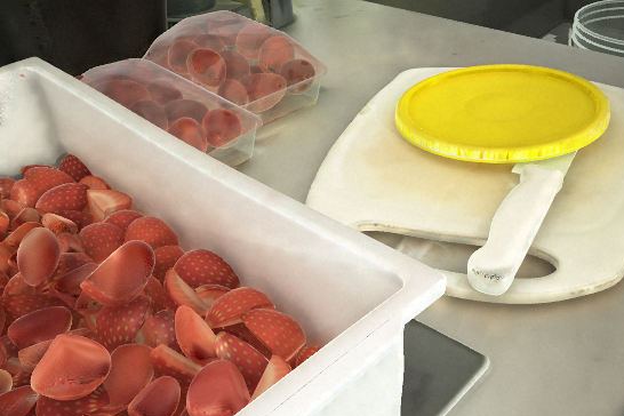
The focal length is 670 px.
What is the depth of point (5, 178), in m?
0.38
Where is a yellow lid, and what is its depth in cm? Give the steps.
Location: (452, 111)
Edge pixels: (395, 113), (610, 113)
Span in pixels = 610 - 395 = 215 px
Actual span: about 16.0 cm
Depth = focal length * actual span / span in pixels = 670 * 16.0 / 215 = 49.9 cm
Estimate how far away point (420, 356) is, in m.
0.34
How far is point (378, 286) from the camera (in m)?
0.24
